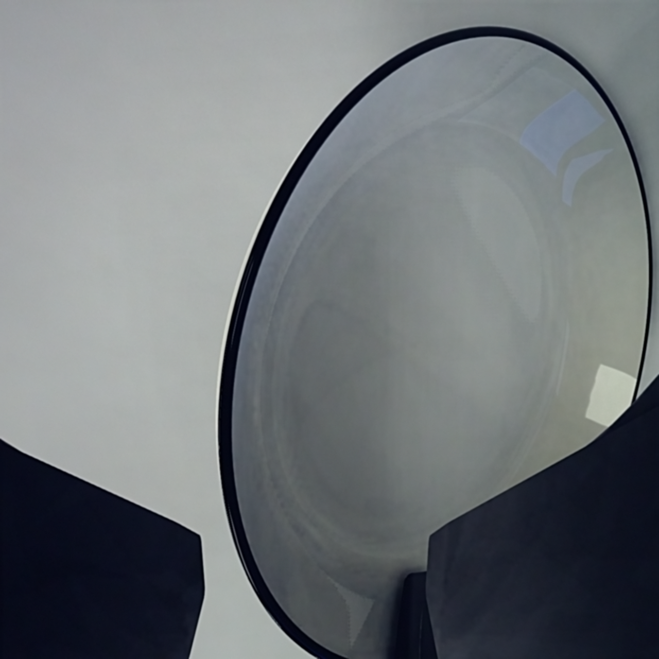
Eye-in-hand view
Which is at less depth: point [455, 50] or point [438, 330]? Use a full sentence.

Depth-wise, of point [455, 50] and point [438, 330], the nearer is point [455, 50].

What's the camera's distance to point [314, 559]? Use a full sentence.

From the lens, point [314, 559] is about 7.3in away.

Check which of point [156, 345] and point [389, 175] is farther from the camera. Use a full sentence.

Of point [156, 345] and point [389, 175], the one sitting further away is point [156, 345].

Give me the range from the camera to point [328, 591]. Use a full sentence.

Point [328, 591] is at a depth of 7.2in.

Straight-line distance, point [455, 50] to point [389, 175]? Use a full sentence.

The vector from point [455, 50] to point [389, 175] has a length of 1.4in.

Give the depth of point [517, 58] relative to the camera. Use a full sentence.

By my estimate, point [517, 58] is 7.1in from the camera.

